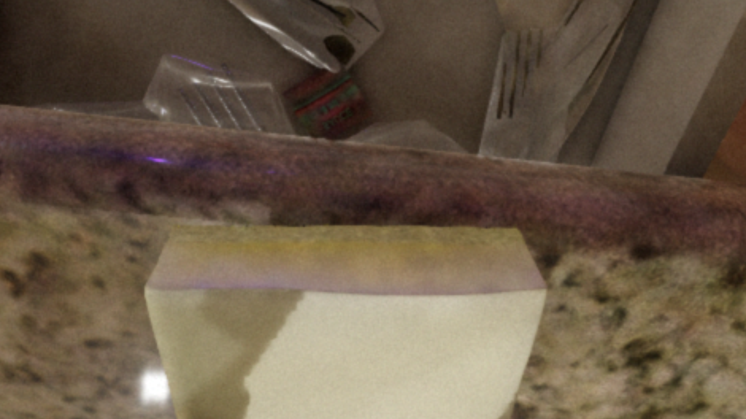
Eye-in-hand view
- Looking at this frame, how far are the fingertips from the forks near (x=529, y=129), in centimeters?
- 18.0 centimeters.
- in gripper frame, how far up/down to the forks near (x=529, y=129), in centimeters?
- 6.3 centimeters up.
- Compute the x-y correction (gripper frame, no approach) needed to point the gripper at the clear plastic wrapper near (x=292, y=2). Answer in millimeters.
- 18 millimeters left, 115 millimeters up.
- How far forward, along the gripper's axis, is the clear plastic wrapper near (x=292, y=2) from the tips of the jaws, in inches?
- 4.8 inches.
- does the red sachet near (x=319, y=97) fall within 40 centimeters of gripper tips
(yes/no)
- Yes.
